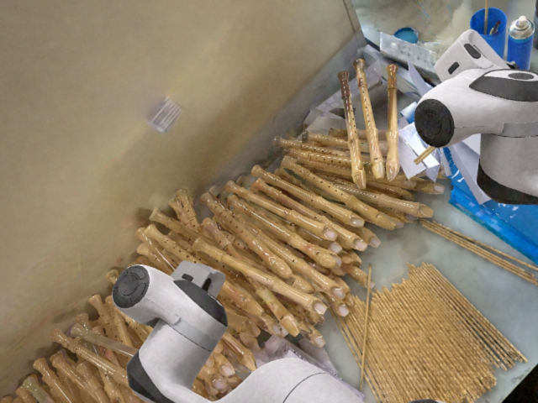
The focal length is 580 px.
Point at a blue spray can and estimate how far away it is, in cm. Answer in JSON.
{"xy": [515, 49], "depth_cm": 125.9}
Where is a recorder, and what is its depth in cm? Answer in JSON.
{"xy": [243, 323], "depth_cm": 115.1}
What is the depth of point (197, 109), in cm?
126.0
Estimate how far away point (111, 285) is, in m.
1.43
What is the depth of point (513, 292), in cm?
125.2
